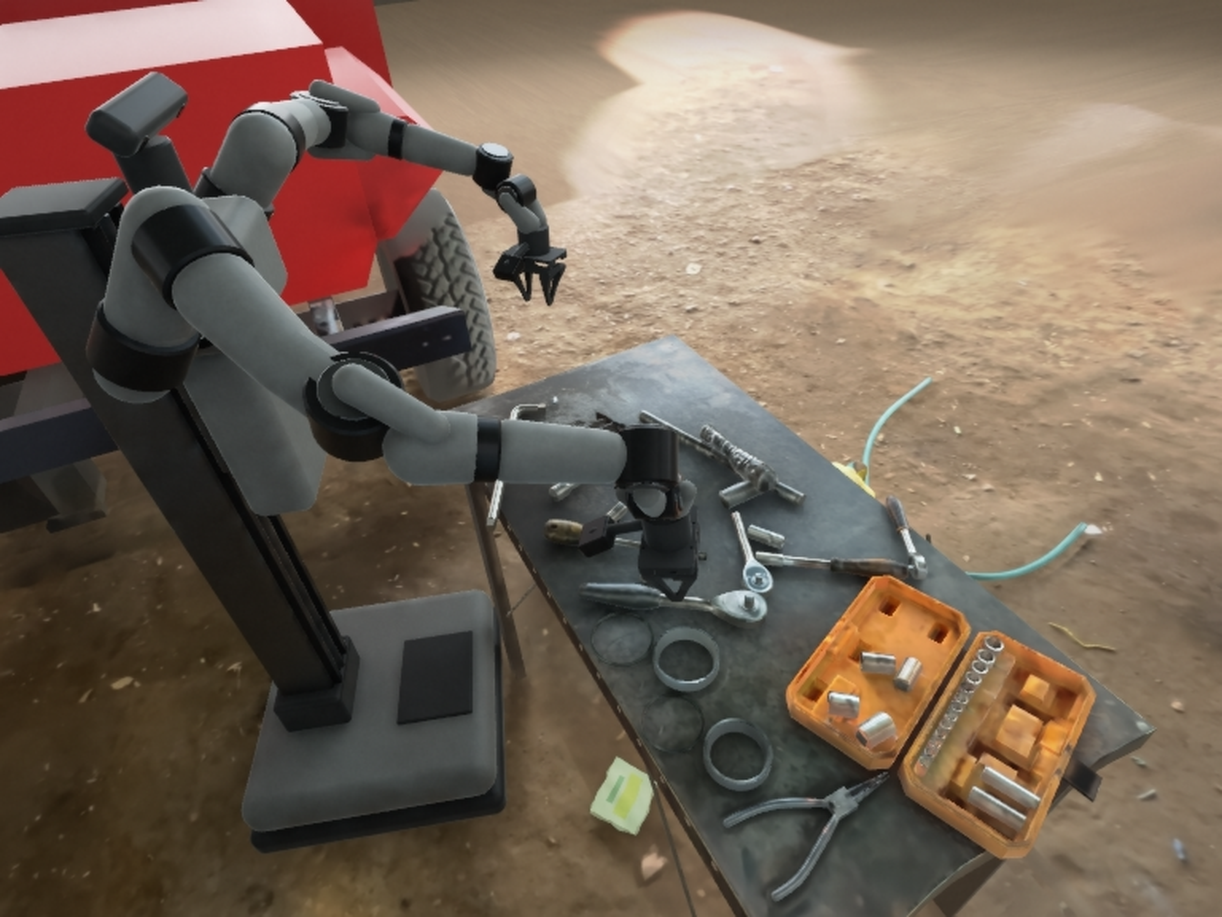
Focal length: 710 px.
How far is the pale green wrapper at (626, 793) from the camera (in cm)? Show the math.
True span: about 11.9 cm
Endpoints: (611, 822), (639, 770)
Span in the image = sqrt((639 - 611)^2 + (822 - 770)^2) = 59 px
Depth = focal length * true span / span in the image = 710 * 11.9 / 59 = 143.2 cm
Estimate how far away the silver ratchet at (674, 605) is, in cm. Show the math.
True span: about 22.5 cm
Endpoints: (595, 601), (768, 610)
Span in the image = sqrt((768 - 595)^2 + (610 - 601)^2) = 173 px
Depth = focal length * true span / span in the image = 710 * 22.5 / 173 = 92.3 cm
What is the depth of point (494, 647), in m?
1.64
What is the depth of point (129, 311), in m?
0.71
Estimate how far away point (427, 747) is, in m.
1.37
